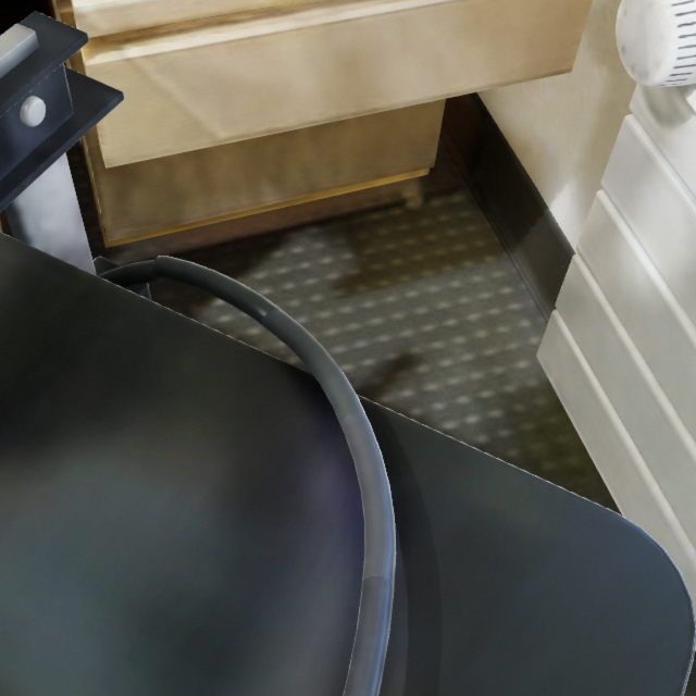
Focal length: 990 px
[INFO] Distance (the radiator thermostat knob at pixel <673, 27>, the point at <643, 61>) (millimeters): 34
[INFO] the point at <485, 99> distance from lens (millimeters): 1177
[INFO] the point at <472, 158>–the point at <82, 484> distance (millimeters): 1115
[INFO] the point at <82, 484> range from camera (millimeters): 185
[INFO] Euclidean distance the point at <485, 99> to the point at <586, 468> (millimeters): 452
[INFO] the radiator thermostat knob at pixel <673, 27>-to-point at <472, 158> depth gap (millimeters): 720
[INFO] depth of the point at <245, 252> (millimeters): 1182
